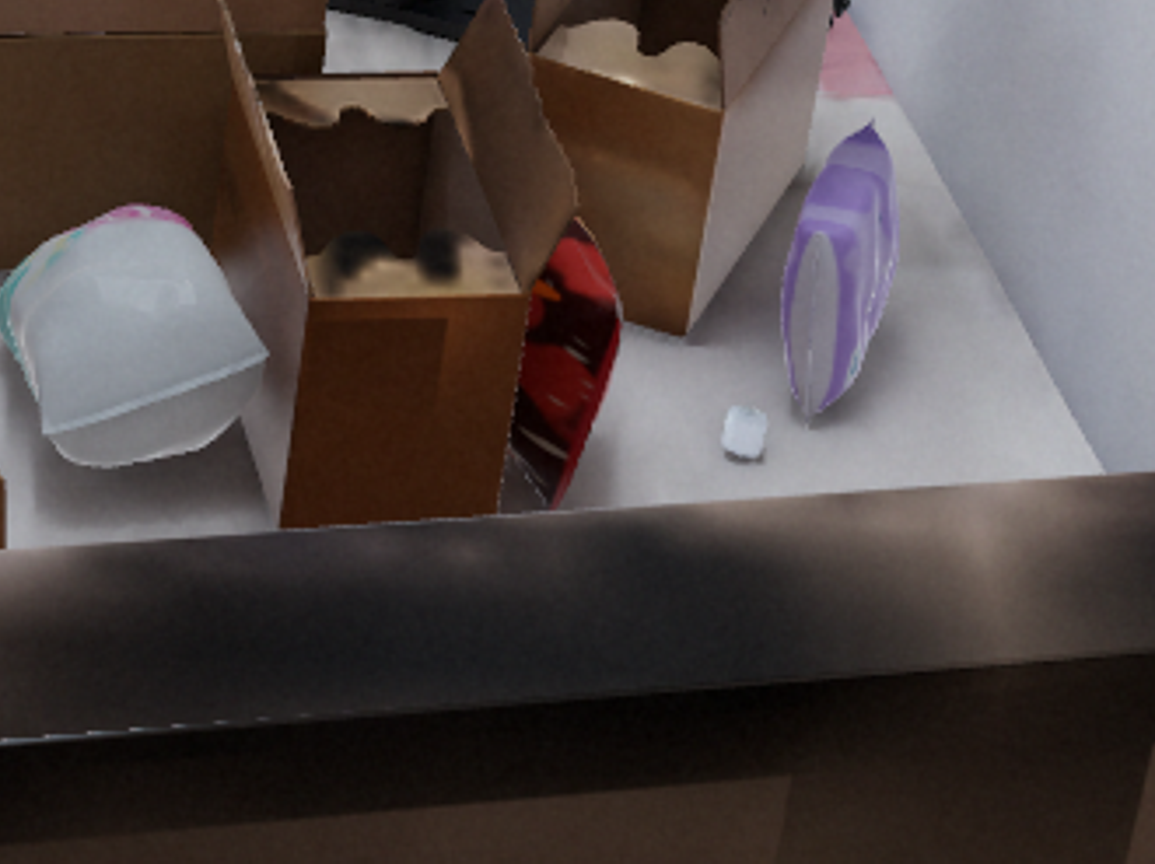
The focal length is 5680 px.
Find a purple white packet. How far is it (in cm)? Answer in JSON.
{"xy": [834, 260], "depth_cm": 286.3}
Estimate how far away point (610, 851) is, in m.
2.017
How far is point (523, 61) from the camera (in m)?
2.790
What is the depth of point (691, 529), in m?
2.071
